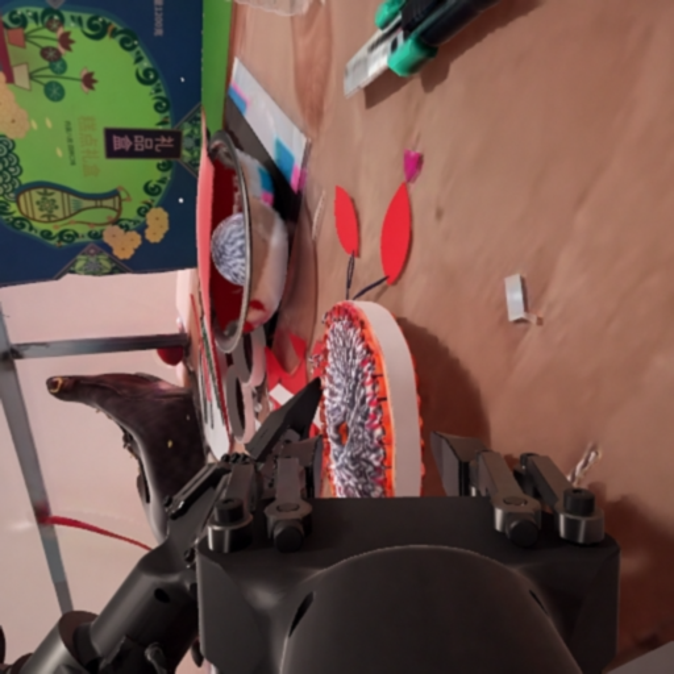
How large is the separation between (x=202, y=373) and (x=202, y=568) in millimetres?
644

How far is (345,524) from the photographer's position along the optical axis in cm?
12.3

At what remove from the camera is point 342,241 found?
0.315 m

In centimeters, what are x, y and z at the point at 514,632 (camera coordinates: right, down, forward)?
(2.3, 3.9, 6.8)

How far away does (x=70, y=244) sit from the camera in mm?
647

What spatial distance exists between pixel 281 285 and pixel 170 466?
1.522 ft

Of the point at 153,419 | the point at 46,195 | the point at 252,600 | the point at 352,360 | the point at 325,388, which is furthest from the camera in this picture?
the point at 153,419

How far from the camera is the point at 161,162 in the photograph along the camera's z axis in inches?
24.67

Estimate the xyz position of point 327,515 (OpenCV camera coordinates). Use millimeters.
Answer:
(-2, 44, 129)

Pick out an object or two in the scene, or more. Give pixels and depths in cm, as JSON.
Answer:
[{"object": "box cutter", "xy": [395, 36], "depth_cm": 23.0}, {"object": "rounded woven block", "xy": [356, 378], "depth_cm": 22.6}, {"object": "red card sheet", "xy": [202, 216], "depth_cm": 43.6}, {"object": "red paper cutouts", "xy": [278, 373], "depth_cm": 44.0}]

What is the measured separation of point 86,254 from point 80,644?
1.720 feet

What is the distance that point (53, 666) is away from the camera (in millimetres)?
244

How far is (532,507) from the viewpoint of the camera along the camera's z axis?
4.52 inches

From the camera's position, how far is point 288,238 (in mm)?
392

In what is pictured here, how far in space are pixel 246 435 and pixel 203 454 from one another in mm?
302

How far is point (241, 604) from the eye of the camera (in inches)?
4.02

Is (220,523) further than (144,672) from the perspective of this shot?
No

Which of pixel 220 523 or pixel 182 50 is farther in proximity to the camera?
pixel 182 50
